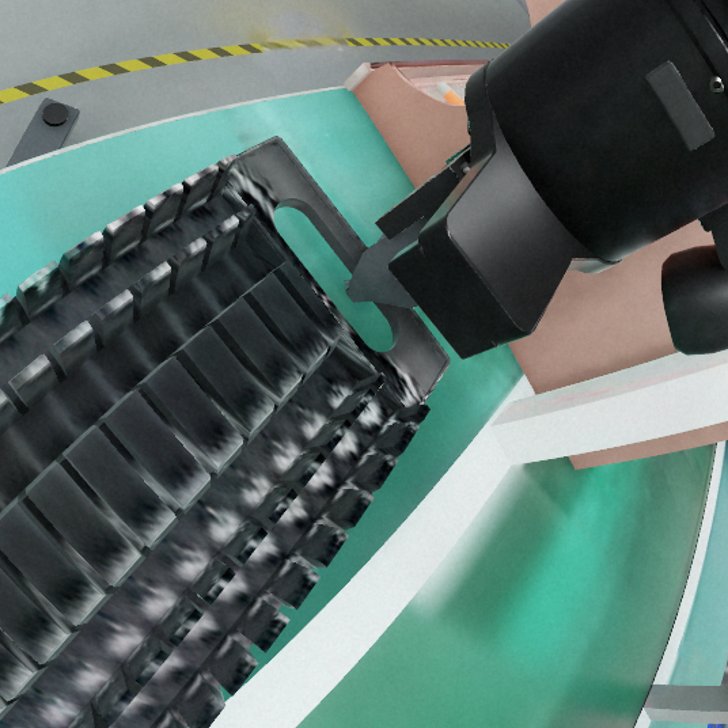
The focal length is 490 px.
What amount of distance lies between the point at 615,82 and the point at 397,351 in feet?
0.421

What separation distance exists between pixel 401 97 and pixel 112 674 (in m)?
0.409

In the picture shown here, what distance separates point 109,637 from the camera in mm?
113

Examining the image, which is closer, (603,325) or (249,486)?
(249,486)

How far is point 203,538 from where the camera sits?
0.138 metres

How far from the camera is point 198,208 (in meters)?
0.156

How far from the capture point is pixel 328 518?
15.0 centimetres

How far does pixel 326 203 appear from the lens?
0.184 metres

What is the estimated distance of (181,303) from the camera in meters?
0.152

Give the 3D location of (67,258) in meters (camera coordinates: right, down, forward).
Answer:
(-0.076, -0.025, 0.109)

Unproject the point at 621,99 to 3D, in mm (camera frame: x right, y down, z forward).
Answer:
(51, -51, 79)

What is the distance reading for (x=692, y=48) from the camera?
0.064 m

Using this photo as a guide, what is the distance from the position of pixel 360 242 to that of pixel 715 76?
14.1 cm

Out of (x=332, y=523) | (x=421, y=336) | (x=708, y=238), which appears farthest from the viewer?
(x=708, y=238)

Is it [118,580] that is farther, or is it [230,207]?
[230,207]

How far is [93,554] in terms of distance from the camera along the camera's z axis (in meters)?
0.106

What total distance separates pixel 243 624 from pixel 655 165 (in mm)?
155

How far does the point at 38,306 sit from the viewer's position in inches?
4.43

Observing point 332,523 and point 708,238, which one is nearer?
point 332,523

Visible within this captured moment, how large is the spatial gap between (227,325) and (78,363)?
0.153ft

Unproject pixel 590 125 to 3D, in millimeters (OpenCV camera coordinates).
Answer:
(47, -48, 86)

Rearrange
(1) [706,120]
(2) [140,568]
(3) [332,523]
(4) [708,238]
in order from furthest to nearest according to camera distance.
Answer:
(4) [708,238]
(3) [332,523]
(2) [140,568]
(1) [706,120]
